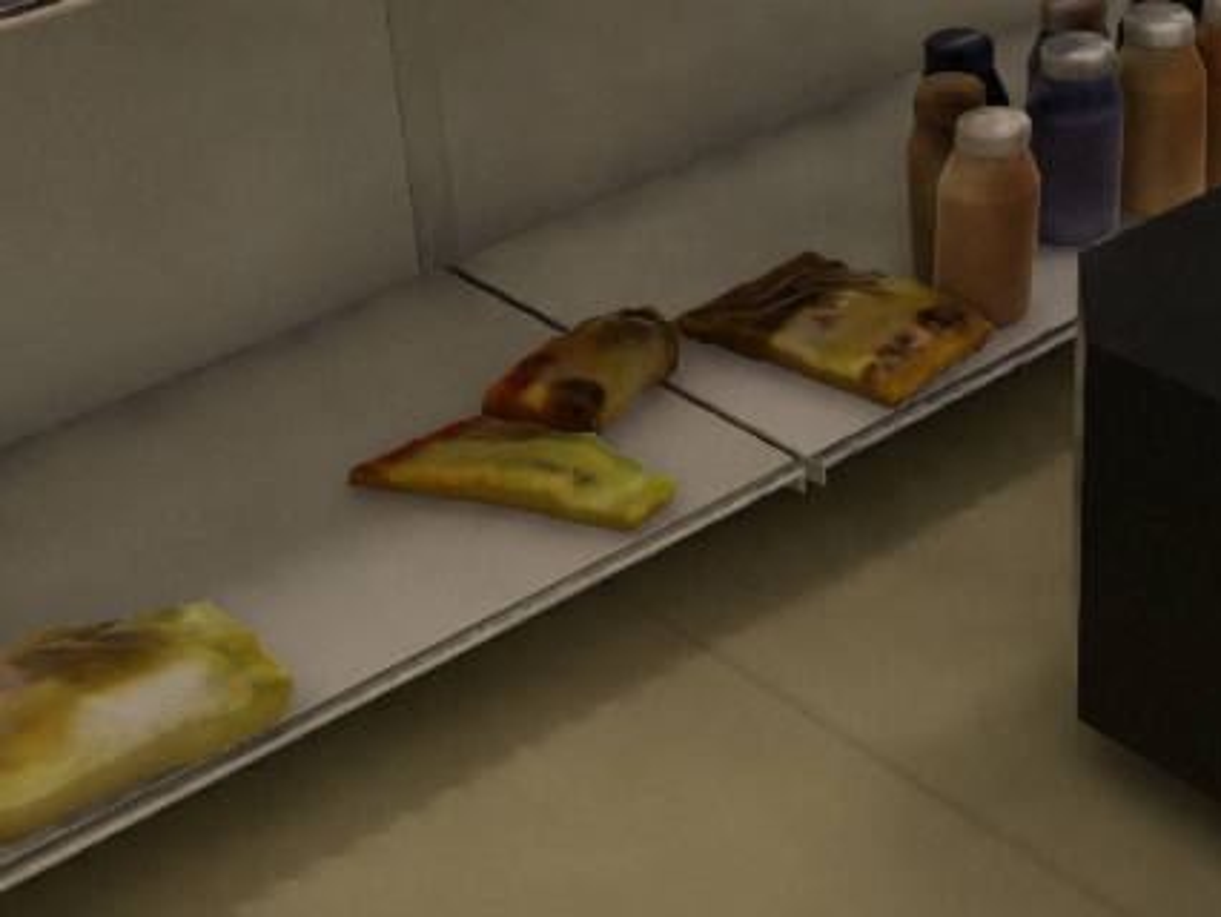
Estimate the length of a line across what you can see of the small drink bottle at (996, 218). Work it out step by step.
Real size ≈ 5.6 cm
Edge pixels: (937, 215), (1037, 221)
Size in pixels = sqrt((1037 - 937)^2 + (221 - 215)^2) = 100 px
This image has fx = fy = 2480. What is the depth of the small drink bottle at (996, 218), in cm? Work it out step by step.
Depth = focal length * real size / size in pixels = 2480 * 5.6 / 100 = 138.9 cm
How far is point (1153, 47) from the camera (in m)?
1.50
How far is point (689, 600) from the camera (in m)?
1.38
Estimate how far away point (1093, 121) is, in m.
1.48
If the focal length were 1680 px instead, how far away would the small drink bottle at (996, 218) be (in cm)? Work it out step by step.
Depth = focal length * real size / size in pixels = 1680 * 5.6 / 100 = 94.1 cm
